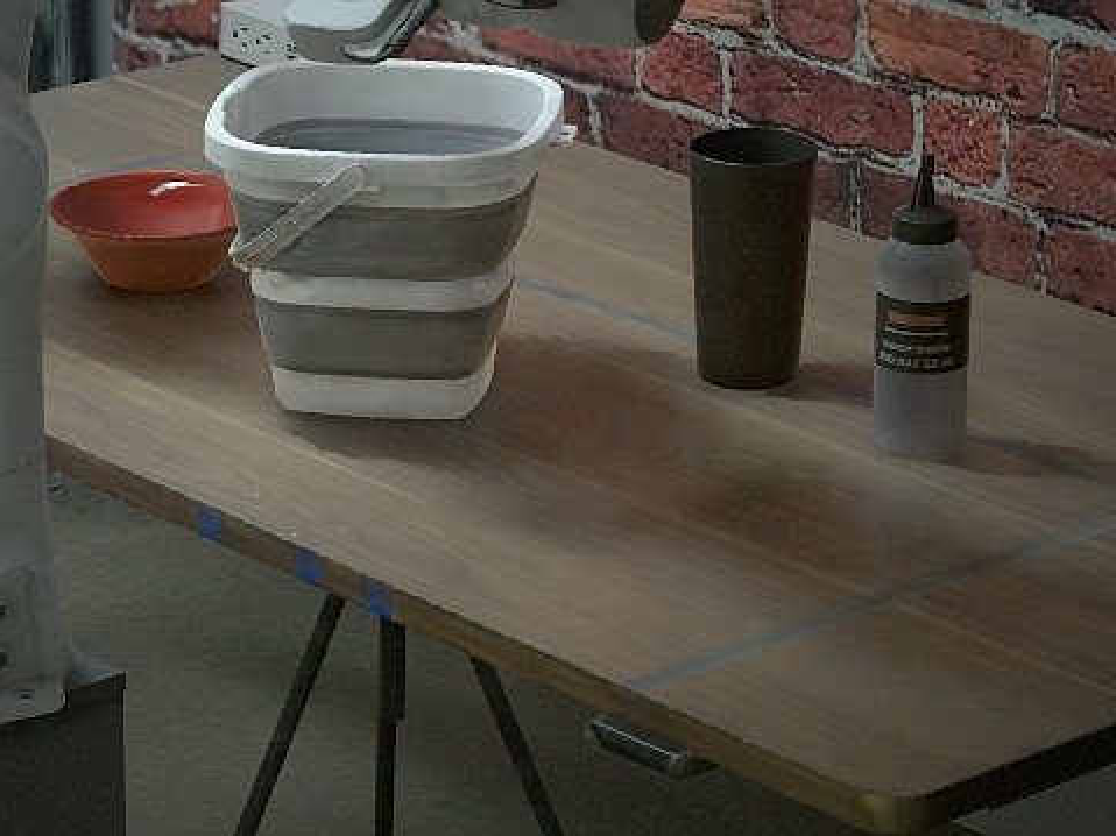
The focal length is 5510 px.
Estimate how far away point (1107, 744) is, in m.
3.271
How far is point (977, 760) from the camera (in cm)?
321.8
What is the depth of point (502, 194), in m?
3.697
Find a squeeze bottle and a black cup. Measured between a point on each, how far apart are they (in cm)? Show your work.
Squeeze bottle: at (923, 294), depth ≈ 365.2 cm
Black cup: at (749, 213), depth ≈ 377.2 cm
Difference in the image plane ≈ 12.3 cm
Depth difference = 377.2 - 365.2 = 12.0 cm
Straight-line distance = sqrt(difference in the image plane^2 + depth difference^2) = sqrt(12.3^2 + 12.0^2) = 17.2 cm
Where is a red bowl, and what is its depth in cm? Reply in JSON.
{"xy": [159, 254], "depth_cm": 400.1}
